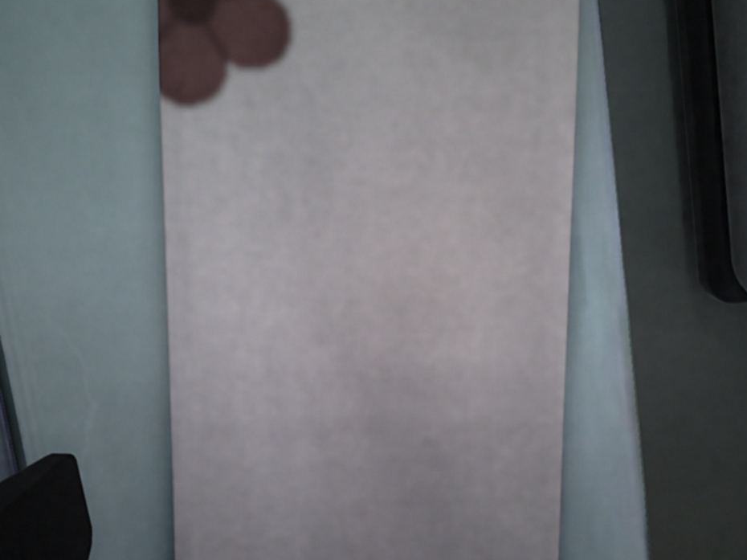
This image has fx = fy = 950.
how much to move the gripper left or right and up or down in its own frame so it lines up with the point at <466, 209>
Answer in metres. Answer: 0.006 meters right and 0.015 meters up
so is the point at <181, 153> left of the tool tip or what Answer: Yep
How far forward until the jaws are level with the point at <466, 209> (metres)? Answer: 0.052 meters
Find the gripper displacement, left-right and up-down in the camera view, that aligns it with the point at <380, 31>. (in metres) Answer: 0.008 meters left and 0.041 meters up
